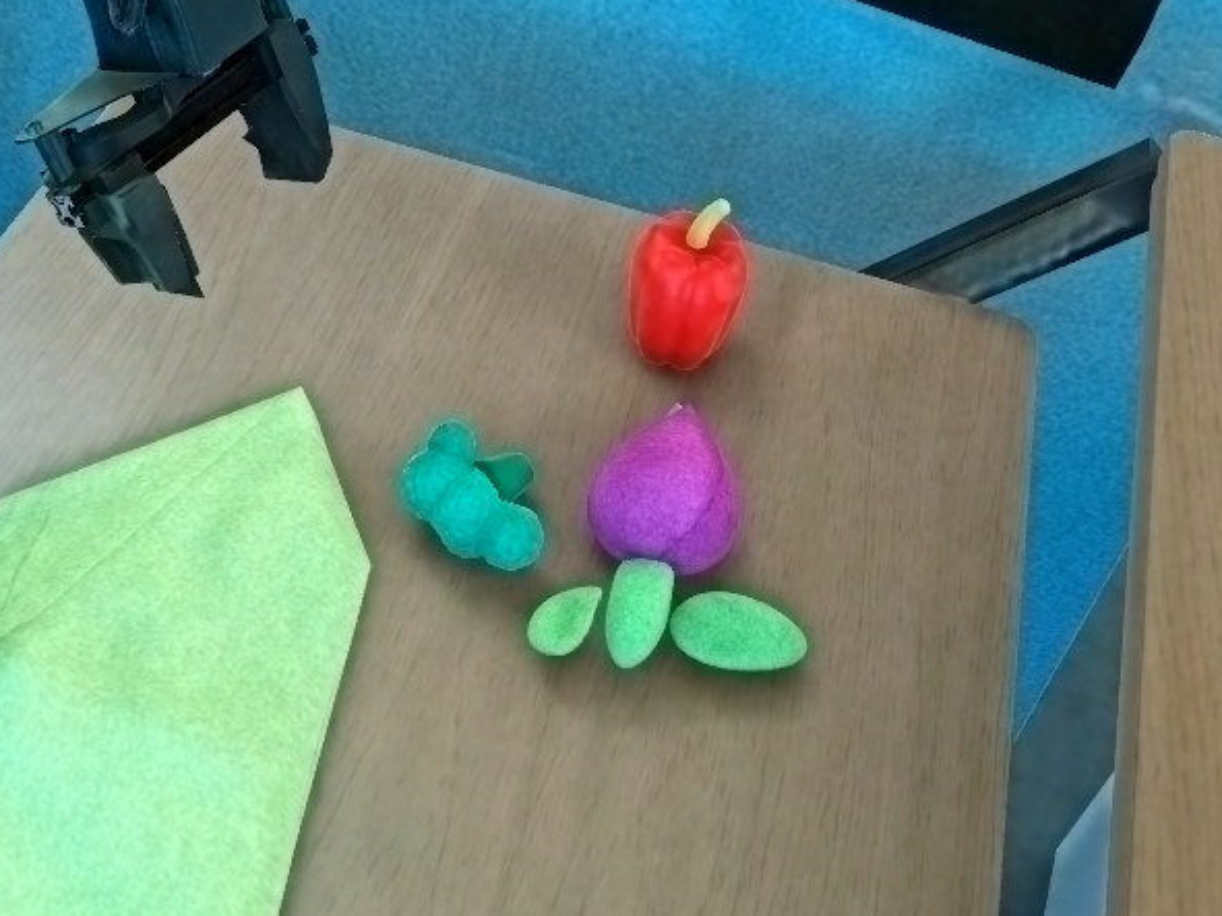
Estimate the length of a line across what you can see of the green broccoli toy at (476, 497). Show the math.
Actual span ≈ 5.3 cm
Opposite edges: (408, 463), (541, 531)
Span in the image = sqrt((541 - 408)^2 + (531 - 463)^2) = 149 px
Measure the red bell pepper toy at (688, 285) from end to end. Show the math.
Actual span ≈ 6.5 cm
Opposite edges: (688, 211), (688, 369)
Span in the image = 369 - 211 = 158 px
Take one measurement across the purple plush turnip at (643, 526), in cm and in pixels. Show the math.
Actual span ≈ 4.9 cm
Opposite edges: (591, 487), (701, 570)
Span in the image = sqrt((701 - 591)^2 + (570 - 487)^2) = 138 px
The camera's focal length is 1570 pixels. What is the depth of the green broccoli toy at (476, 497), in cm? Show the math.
Distance from the camera = focal length * actual span / span in the image = 1570 * 5.3 / 149 = 55.8 cm
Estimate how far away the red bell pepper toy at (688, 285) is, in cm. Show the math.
Distance from the camera = focal length * actual span / span in the image = 1570 * 6.5 / 158 = 64.6 cm
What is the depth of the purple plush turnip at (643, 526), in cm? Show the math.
Distance from the camera = focal length * actual span / span in the image = 1570 * 4.9 / 138 = 55.7 cm
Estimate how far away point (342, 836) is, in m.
0.494
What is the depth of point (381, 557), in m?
0.570
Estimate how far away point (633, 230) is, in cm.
71.3
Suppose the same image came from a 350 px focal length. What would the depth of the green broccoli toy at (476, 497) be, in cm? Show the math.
Distance from the camera = focal length * actual span / span in the image = 350 * 5.3 / 149 = 12.4 cm
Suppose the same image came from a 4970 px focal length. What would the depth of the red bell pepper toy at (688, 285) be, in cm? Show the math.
Distance from the camera = focal length * actual span / span in the image = 4970 * 6.5 / 158 = 204.5 cm
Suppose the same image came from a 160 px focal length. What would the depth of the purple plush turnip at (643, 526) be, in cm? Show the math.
Distance from the camera = focal length * actual span / span in the image = 160 * 4.9 / 138 = 5.7 cm
